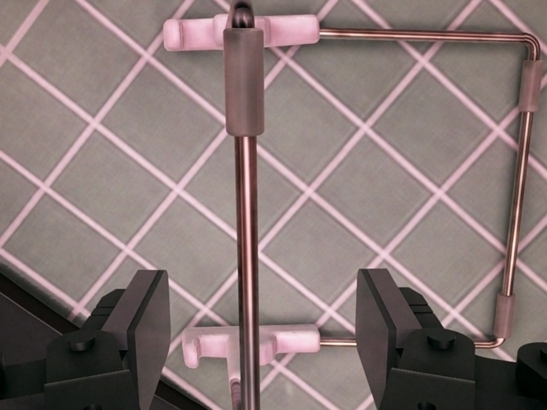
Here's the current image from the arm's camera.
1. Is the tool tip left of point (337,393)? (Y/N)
Y.
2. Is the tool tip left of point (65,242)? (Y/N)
N.
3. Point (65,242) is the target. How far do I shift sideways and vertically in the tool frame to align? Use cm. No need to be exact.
left by 9, down by 3
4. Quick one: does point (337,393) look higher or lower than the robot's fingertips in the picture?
Lower.
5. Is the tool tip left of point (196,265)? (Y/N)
N.
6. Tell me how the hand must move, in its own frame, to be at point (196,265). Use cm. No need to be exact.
left by 3, down by 4, forward by 14
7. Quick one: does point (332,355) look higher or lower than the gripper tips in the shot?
Lower.
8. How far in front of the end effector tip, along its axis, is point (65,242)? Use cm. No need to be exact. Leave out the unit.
14
